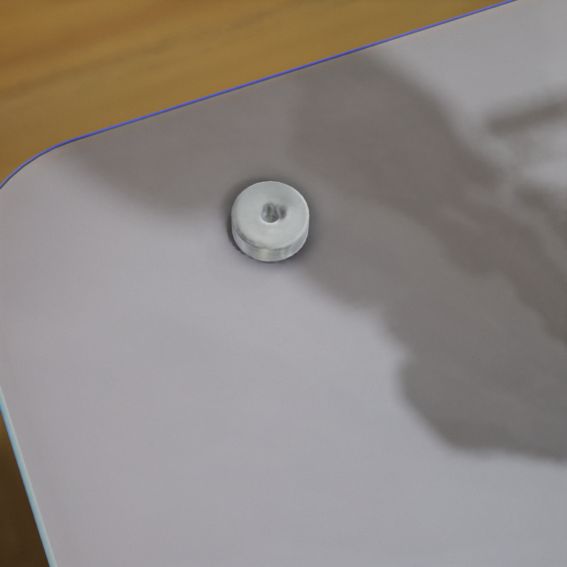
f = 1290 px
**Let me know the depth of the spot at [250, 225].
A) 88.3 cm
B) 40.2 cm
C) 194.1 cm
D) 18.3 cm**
B) 40.2 cm

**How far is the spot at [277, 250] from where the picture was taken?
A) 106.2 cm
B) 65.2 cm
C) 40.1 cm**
C) 40.1 cm

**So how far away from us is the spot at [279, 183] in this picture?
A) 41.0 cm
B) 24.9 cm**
A) 41.0 cm

